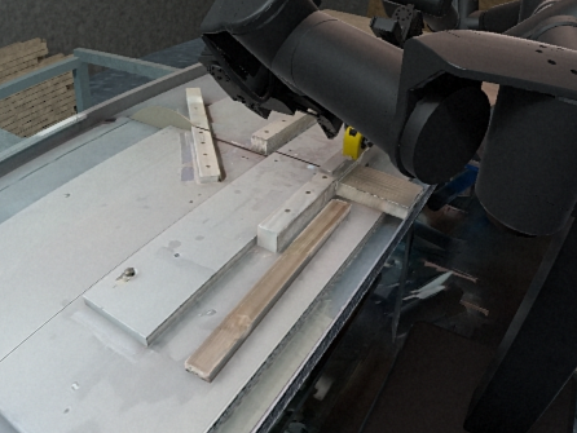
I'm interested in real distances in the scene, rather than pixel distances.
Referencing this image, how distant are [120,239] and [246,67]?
1.294 ft

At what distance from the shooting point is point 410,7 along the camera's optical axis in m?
0.848

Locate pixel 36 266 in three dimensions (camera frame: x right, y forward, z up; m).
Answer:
(-0.394, 0.685, -0.074)

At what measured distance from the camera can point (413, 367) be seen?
4.313ft

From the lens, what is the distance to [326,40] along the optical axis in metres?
0.370

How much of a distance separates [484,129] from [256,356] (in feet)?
1.283

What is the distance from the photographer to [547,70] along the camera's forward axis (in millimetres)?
240

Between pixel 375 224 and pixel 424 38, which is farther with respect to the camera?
pixel 375 224

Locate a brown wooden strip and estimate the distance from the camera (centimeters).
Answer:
(207, 353), 55.8 centimeters

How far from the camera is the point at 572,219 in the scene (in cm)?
76.2

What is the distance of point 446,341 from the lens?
4.586ft

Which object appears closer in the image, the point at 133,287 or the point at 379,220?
the point at 133,287

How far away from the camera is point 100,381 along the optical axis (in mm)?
531

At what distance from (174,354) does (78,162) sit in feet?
1.934

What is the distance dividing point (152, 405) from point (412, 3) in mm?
840

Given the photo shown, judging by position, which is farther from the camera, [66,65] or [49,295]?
[66,65]

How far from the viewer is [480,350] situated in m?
1.369

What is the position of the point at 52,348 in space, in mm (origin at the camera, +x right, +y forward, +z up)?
(-310, 564, -166)
